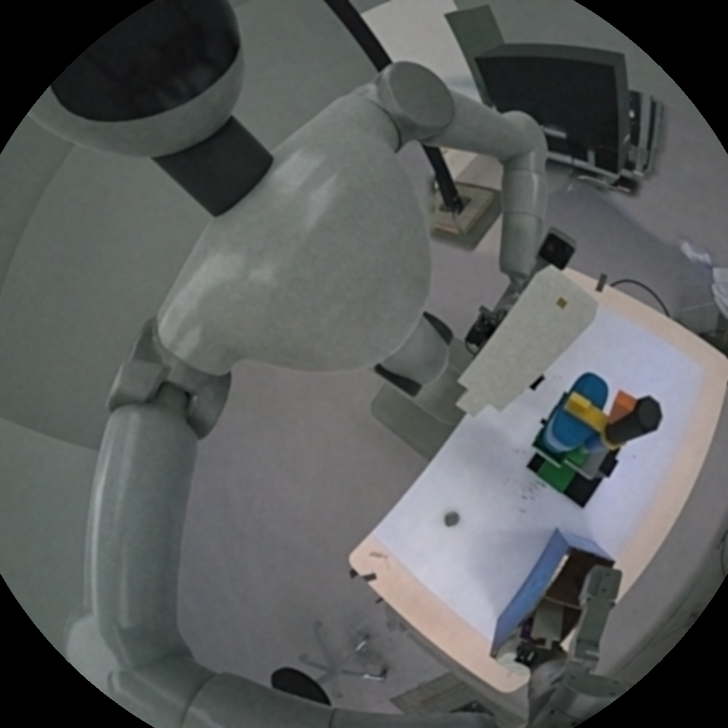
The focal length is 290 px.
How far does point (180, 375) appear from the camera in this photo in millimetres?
231

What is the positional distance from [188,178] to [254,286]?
110 millimetres

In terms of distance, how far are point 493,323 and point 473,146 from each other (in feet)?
0.945

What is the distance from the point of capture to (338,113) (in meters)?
0.219

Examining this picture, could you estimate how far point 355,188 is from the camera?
0.680 ft

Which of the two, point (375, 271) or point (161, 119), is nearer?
point (161, 119)

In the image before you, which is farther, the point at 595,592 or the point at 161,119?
the point at 595,592

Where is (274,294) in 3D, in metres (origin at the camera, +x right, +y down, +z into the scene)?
(-0.070, -0.054, 0.213)

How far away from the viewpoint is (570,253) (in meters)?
0.269

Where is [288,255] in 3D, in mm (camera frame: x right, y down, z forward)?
(-57, -82, 203)

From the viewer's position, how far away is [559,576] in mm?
378

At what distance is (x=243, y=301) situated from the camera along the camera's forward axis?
0.691 ft

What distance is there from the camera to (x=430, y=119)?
0.241 m

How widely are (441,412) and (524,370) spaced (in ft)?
2.301

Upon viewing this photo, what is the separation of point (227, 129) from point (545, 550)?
2.553 ft

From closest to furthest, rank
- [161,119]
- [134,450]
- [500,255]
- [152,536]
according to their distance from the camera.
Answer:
1. [161,119]
2. [152,536]
3. [134,450]
4. [500,255]

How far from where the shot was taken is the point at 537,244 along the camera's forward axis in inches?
15.83
